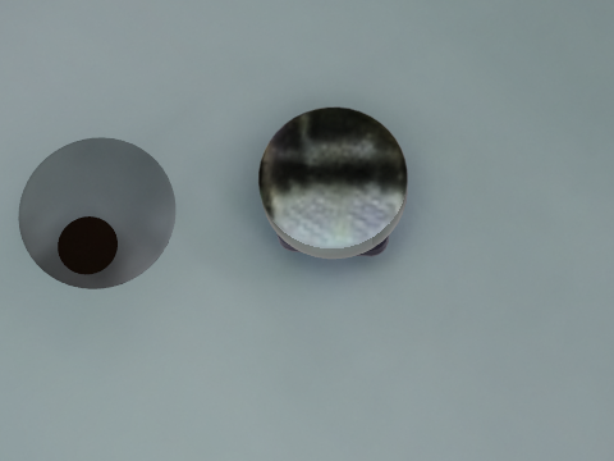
> the camera and the small jar located at (x=347, y=202) more than 50 centimetres apart?
yes
> Find the distance between the point at (x=293, y=160) and the camera. (in cm) A rough figure will do. Spell it out.
eighty-one centimetres
> In three-dimensional space, how far apart are the point at (x=293, y=160) and the small jar located at (x=347, y=202) (cm)? A rough figure will do. Spell it out.
three centimetres
